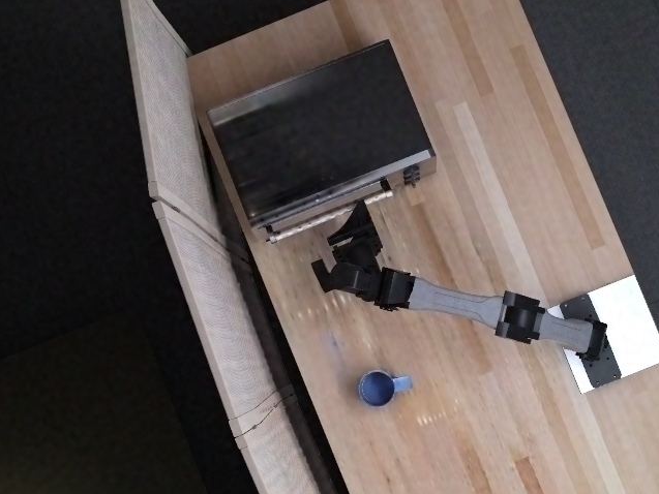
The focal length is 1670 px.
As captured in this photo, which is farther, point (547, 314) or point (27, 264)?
point (27, 264)

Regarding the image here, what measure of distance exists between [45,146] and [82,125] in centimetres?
11.5

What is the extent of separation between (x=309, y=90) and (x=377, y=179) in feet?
0.764

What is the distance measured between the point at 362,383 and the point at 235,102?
2.241ft

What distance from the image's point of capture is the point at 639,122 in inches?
176.02

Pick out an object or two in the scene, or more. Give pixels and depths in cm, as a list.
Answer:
- blue mug (373, 383): 366.9 cm
- black toaster oven (309, 158): 348.0 cm

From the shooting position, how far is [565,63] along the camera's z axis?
4486mm

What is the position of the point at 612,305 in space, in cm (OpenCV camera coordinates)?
(62.0, 12.8, 365.6)

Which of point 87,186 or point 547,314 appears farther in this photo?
point 87,186

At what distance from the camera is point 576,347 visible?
347.7 centimetres

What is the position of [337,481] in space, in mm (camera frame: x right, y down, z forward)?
(22, 622, 4438)

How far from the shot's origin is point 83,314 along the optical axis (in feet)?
14.709

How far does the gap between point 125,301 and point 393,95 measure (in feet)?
4.236

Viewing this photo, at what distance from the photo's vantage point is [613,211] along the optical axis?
445.9 cm

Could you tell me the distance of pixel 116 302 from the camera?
14.707 ft

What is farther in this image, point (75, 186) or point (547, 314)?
point (75, 186)

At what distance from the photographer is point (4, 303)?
14.735 ft

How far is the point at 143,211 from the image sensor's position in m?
4.495
